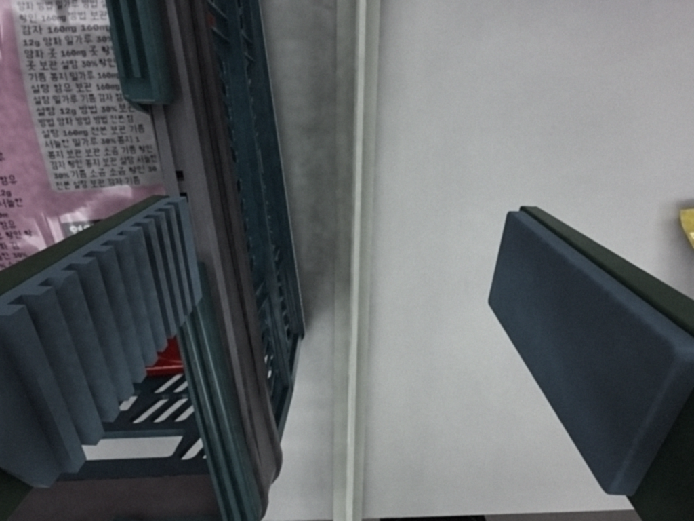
Say the depth of the divider at (358, 250).
24 cm

Report the depth value at pixel (185, 439).
20 cm

Say the depth of pixel (632, 161).
28 cm

Which one is closer to the lens, pixel (290, 495) or pixel (80, 17), in this image?
pixel (80, 17)

Tell me the distance from the viewpoint to pixel (173, 271).
7 cm

Depth estimate for pixel (505, 450), please.
35 cm

need distance the divider at (358, 250) to pixel (505, 450)
26 cm

